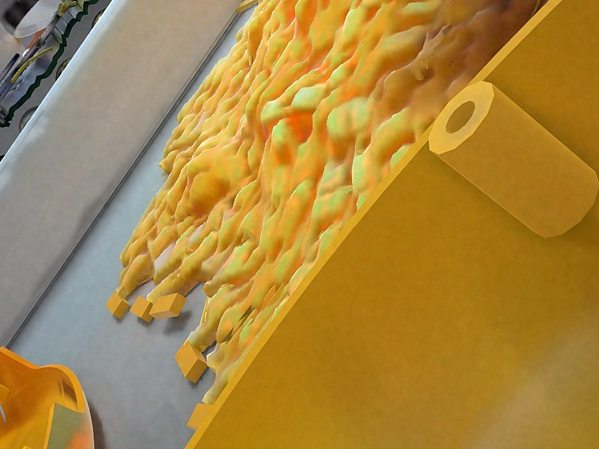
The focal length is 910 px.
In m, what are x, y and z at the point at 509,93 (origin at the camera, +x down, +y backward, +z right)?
(-0.011, -0.077, 0.018)

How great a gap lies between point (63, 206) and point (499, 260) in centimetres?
28.3

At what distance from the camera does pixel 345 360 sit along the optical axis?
0.083 meters

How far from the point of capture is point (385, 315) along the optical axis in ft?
0.269

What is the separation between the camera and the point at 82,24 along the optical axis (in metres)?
0.503

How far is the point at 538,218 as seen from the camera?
0.235 feet

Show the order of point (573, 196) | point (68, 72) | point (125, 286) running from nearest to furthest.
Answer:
point (573, 196) < point (125, 286) < point (68, 72)

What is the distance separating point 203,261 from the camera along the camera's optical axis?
21.5cm

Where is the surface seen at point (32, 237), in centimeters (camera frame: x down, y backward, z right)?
(0.5, -34.1, -10.1)

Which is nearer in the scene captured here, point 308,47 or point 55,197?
point 308,47

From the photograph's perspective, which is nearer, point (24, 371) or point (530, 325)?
point (530, 325)

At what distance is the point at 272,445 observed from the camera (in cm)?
8.3

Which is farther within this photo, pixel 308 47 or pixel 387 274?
pixel 308 47

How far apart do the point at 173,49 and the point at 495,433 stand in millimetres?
284

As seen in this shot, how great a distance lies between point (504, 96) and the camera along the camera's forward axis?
0.226 ft

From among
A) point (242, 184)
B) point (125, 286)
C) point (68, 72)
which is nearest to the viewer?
point (242, 184)

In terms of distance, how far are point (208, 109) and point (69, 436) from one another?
13.7cm

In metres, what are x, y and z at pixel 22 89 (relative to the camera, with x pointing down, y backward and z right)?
(-0.071, -0.473, -0.144)

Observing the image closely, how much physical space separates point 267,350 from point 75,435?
0.387 ft

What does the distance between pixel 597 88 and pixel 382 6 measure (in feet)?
0.415

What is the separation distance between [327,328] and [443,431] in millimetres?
14

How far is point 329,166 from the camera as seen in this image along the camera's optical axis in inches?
7.09

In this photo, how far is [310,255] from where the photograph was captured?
0.169m
